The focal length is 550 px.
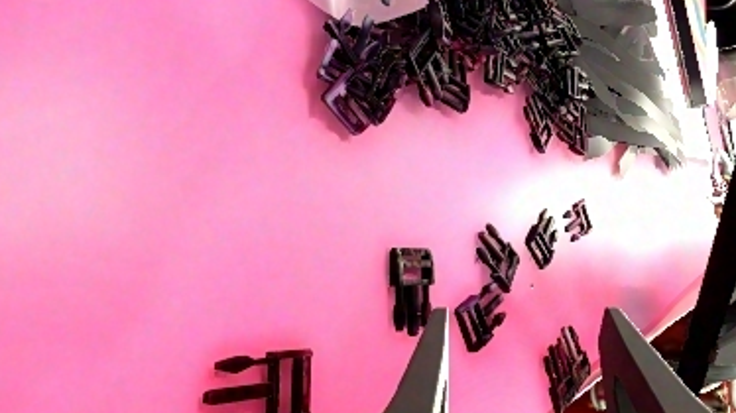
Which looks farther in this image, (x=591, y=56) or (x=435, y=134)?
(x=591, y=56)

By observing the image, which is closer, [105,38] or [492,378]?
[105,38]

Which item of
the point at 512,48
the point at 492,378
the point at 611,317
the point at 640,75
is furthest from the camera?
the point at 640,75

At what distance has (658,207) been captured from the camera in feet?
1.617

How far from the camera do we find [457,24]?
26.1cm

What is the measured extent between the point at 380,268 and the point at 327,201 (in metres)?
0.036

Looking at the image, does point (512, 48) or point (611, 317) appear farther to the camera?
point (512, 48)

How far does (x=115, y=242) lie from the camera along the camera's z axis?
0.532 ft

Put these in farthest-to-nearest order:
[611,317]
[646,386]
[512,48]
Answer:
[512,48], [611,317], [646,386]

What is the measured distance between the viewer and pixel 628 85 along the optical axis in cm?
42.8

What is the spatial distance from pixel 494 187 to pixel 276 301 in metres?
0.149

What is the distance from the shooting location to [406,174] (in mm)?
246

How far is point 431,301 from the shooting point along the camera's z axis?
24.4cm

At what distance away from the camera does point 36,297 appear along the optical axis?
0.149 metres

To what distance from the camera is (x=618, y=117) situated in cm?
42.6

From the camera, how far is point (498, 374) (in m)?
0.268

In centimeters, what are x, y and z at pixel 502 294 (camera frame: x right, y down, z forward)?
(7.4, 4.6, 28.3)

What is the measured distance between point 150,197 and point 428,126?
13.4 centimetres

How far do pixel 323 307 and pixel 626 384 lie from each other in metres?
0.119

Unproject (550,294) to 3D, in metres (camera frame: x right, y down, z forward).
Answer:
(0.112, 0.052, 0.317)

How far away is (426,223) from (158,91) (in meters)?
0.123

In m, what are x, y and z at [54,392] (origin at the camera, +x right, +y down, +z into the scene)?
(-0.070, 0.043, 0.148)

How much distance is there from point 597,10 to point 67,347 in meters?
0.430
